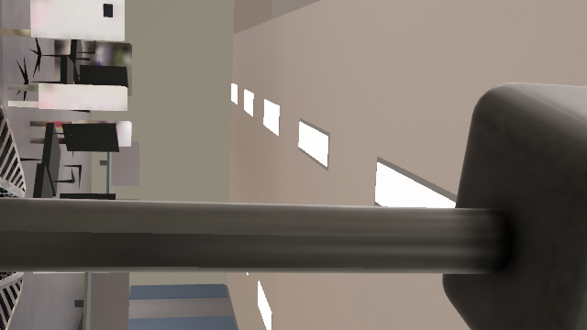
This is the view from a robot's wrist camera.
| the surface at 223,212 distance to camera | 17.4 cm |
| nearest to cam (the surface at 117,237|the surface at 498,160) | The surface at 117,237 |
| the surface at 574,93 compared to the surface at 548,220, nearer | The surface at 548,220 |
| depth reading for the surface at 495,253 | 18.5 cm |
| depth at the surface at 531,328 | 17.6 cm |
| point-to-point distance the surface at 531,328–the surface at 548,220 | 2.9 cm |
